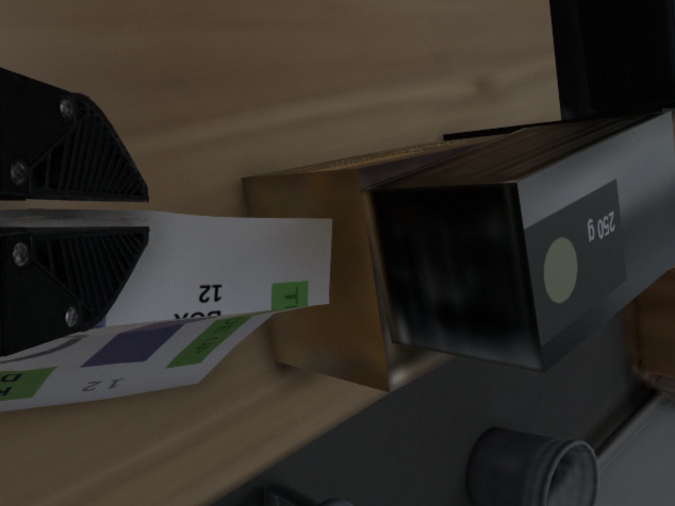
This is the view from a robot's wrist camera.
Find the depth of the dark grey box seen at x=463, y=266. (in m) 0.253 meters
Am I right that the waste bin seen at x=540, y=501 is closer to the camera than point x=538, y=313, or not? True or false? False
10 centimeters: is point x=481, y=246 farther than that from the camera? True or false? True
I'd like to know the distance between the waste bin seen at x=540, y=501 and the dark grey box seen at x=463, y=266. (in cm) 147.4 centimeters
